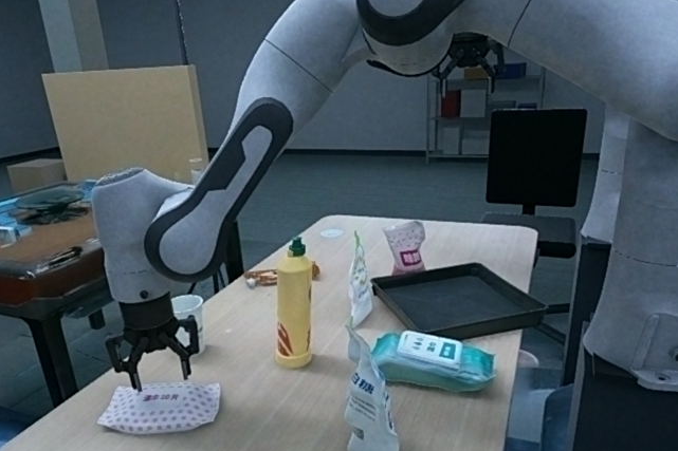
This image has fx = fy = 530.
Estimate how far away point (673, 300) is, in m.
0.610
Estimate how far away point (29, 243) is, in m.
1.641
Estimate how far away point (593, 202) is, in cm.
110.0
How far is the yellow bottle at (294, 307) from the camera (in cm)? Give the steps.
Physical size ≈ 20.5 cm
Endpoints: (294, 256), (294, 367)
Size in the image = 367 − 256 = 111 px
Distance = focal length × physical size / size in the image = 530 × 20.5 / 111 = 97.9 cm
